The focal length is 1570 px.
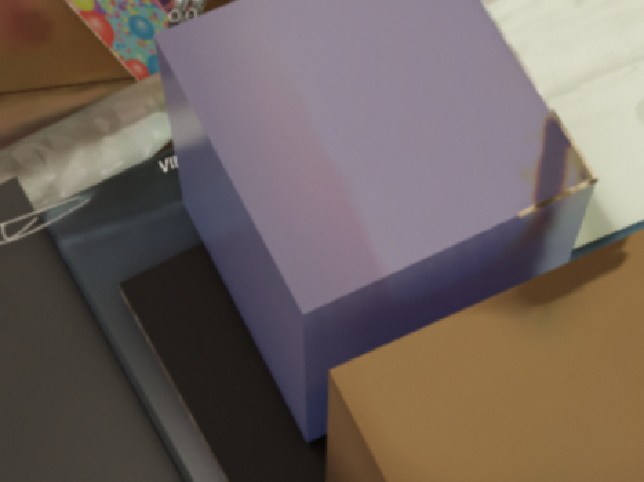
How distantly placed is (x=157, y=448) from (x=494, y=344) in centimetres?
39.6

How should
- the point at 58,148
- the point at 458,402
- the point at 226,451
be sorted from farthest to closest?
the point at 58,148, the point at 226,451, the point at 458,402

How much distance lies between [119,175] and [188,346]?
18.7 centimetres

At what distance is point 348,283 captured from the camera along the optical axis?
1.026m

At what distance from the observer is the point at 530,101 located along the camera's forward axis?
108.4 cm

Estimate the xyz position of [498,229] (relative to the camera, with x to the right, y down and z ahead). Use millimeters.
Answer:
(118, -8, 1051)

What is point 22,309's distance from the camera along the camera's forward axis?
1.352 metres

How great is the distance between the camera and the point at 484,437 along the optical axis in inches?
38.63

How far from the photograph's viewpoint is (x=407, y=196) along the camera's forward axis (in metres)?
1.053

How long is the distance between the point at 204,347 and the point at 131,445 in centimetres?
10.1

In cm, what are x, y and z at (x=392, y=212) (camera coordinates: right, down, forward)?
(4.7, -1.9, 104.7)

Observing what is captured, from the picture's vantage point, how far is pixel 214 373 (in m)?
1.287

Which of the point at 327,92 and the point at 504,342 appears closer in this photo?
the point at 504,342

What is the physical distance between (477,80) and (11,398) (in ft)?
1.627

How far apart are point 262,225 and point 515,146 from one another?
0.181 m

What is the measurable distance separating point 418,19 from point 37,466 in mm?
490

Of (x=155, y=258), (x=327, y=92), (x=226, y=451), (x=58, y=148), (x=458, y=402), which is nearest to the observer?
(x=458, y=402)

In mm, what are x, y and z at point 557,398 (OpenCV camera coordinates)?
(149, 100, 992)

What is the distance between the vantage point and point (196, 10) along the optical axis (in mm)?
1228

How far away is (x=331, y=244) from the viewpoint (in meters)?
1.037

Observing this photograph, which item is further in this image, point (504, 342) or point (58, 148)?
point (58, 148)

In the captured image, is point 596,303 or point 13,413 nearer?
point 596,303

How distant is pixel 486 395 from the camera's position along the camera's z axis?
99.3cm
